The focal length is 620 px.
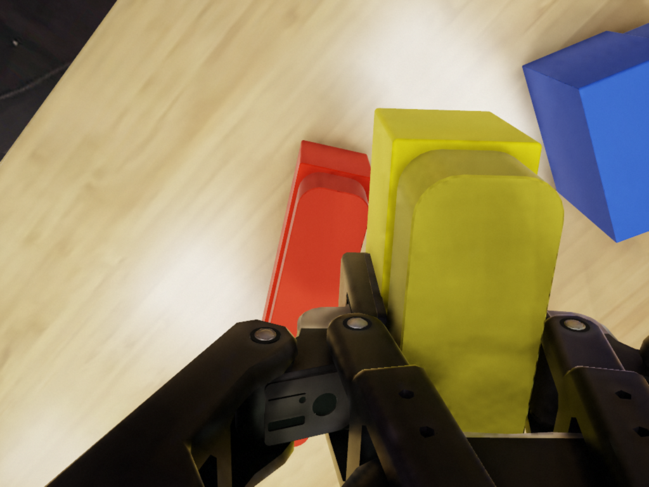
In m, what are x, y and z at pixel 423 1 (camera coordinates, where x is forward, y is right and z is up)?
(0.261, 0.042, 0.102)

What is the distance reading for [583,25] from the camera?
0.872 ft

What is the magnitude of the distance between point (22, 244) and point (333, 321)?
9.12 inches

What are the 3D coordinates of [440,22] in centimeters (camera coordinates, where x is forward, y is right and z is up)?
(26.4, 5.0, 9.4)

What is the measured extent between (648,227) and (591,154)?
0.123ft

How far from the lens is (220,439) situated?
0.326ft

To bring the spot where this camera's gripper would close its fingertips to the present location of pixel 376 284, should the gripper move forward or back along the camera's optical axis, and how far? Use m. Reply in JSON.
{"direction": "back", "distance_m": 0.024}

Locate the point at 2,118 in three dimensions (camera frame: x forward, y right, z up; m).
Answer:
(1.051, -0.548, 0.212)

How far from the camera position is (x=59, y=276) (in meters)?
0.308

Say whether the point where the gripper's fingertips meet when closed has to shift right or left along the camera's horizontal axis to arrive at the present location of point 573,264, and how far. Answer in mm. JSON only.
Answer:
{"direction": "right", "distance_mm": 98}

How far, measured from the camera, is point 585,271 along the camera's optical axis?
12.30 inches

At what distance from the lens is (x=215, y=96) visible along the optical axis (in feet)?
0.901

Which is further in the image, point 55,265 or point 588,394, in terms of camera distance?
point 55,265

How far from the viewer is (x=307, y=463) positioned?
0.358m

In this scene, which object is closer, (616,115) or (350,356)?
(350,356)

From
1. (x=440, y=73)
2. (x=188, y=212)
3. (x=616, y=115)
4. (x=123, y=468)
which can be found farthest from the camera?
(x=188, y=212)

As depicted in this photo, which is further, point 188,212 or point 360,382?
point 188,212

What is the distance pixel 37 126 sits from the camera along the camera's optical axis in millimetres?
278

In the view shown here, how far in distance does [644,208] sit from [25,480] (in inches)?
13.92

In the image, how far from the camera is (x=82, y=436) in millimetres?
347

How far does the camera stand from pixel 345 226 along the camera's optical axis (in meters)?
0.237

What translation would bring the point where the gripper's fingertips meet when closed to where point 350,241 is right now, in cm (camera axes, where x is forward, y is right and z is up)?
(6.9, -1.8, 1.3)

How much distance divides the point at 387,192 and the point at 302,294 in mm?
121

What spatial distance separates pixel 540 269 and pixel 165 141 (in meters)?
0.207

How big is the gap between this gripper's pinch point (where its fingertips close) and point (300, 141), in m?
0.133

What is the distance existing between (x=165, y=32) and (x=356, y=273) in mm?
166

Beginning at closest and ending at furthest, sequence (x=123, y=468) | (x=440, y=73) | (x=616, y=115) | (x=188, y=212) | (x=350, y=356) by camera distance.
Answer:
(x=123, y=468) → (x=350, y=356) → (x=616, y=115) → (x=440, y=73) → (x=188, y=212)
